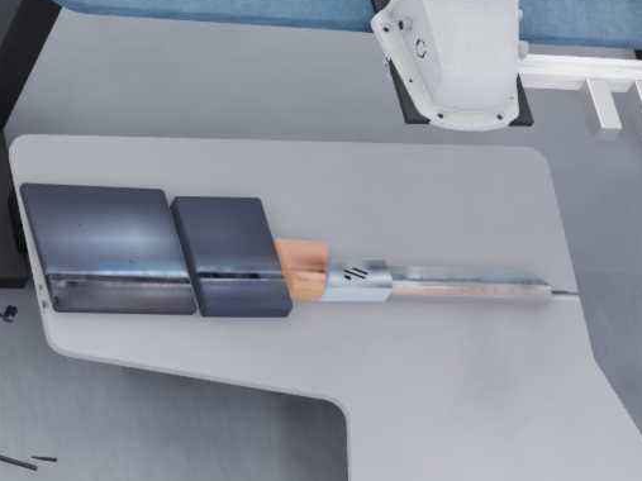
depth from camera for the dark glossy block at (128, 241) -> 4.32 meters
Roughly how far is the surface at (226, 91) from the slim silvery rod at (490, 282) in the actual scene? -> 0.55 meters
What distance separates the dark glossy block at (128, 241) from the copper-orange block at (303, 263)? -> 0.24 meters
